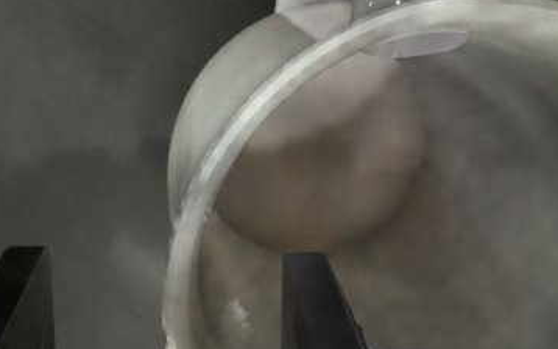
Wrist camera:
the depth at the point at <287, 215>? Answer in a sentence.
Answer:
The z-distance from the camera to the point at <287, 215> is 21.3 centimeters.
Work out how far the point at <122, 340> is from the camera's viewpoint. Answer in a sentence.
Answer:
The z-distance from the camera to the point at <122, 340> is 22.6 centimeters.
What's the camera depth reading for the point at <231, 214>? Answer in a sentence.
Answer:
The z-distance from the camera to the point at <231, 214> is 20.9 centimeters.
How much larger is the depth of the point at <11, 136> than that of the point at <515, 49>? Answer in a sentence.
Answer:
The distance from the camera to the point at <11, 136> exceeds that to the point at <515, 49> by 5.9 centimeters.
